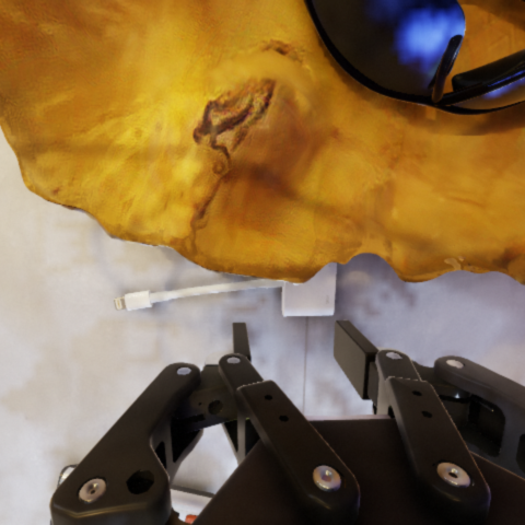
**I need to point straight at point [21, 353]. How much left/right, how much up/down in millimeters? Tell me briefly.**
The offset is 152 millimeters left and 16 millimeters down.

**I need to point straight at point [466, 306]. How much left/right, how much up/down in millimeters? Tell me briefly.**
The offset is 98 millimeters right and 14 millimeters up.

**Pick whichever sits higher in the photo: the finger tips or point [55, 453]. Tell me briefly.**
In the photo, the finger tips appear higher than point [55, 453].

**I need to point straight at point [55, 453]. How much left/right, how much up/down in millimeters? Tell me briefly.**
The offset is 141 millimeters left and 85 millimeters down.

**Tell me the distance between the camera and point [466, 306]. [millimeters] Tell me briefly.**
The camera is 168 millimeters from point [466, 306].

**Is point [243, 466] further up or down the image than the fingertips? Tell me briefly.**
In the image, point [243, 466] appears further down.

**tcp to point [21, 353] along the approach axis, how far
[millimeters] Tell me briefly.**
12 millimeters.

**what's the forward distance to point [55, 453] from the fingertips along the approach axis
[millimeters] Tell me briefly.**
Something like 14 millimeters.

